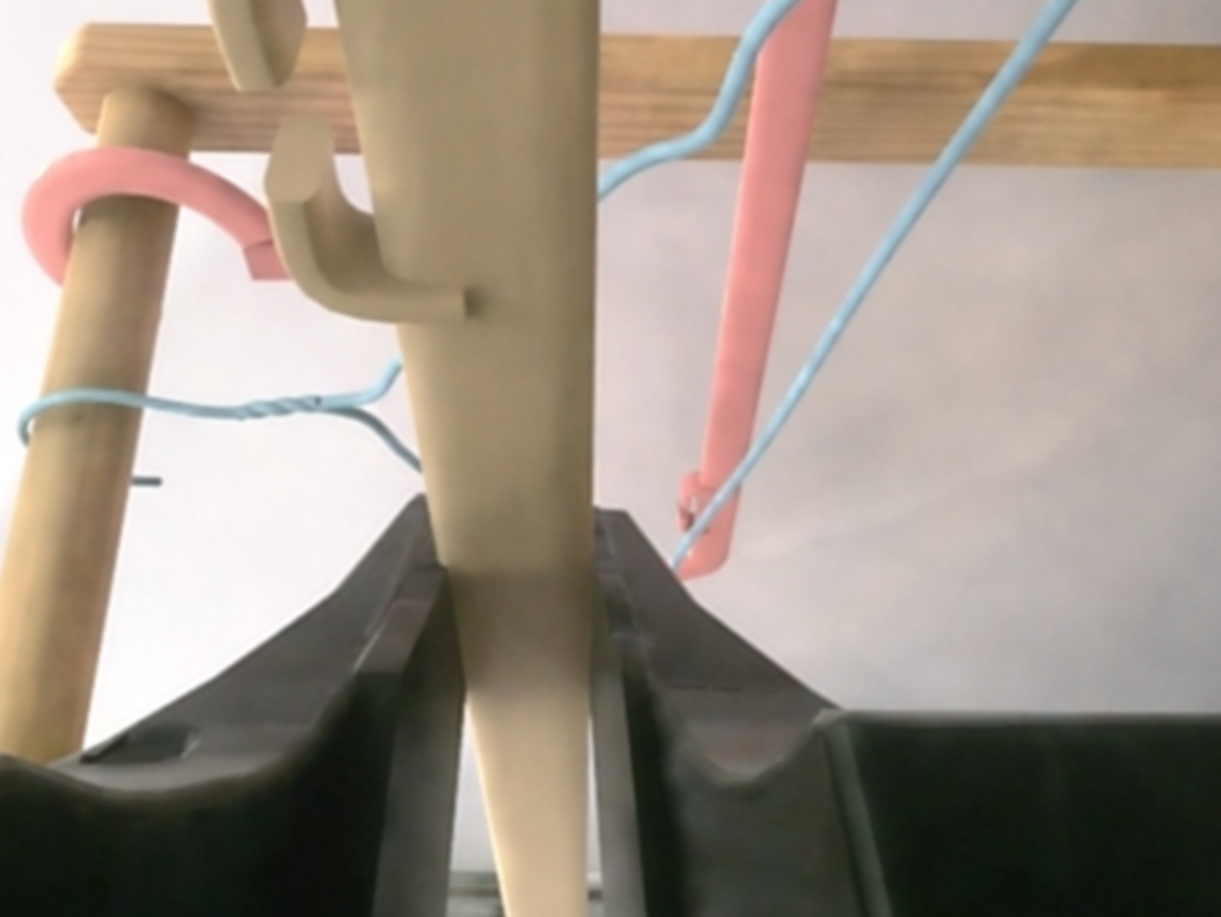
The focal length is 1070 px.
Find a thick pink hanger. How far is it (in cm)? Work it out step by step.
Position in the image: (776, 203)
Edge pixels: (733, 242), (787, 252)
Size in pixels = sqrt((787 - 733)^2 + (252 - 242)^2) = 55 px
Actual size ≈ 1.7 cm
Distance = focal length * actual size / size in pixels = 1070 * 1.7 / 55 = 33.1 cm
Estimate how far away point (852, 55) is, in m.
0.33
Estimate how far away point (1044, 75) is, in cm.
33.1
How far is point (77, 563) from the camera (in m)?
0.28
